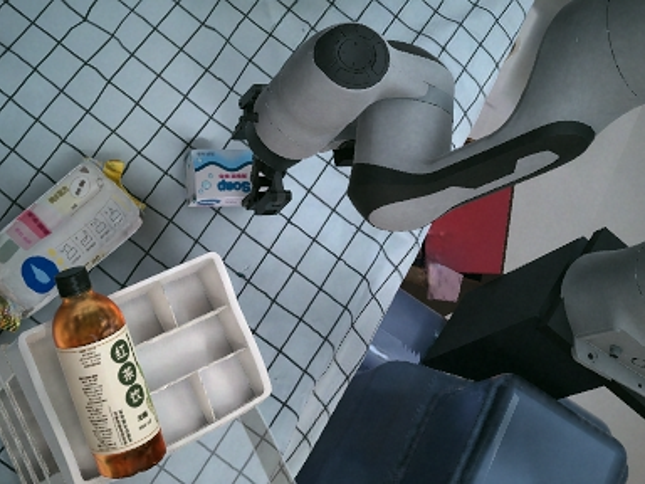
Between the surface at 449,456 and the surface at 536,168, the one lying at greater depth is the surface at 449,456.
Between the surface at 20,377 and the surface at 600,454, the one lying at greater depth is the surface at 600,454.
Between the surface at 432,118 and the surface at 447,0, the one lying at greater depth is the surface at 447,0.
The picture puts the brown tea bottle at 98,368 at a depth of 114 centimeters.
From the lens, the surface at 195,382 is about 125 centimeters away.
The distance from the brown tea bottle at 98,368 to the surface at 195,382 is 14 centimeters.
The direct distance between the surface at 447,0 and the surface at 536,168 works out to 61 centimeters.
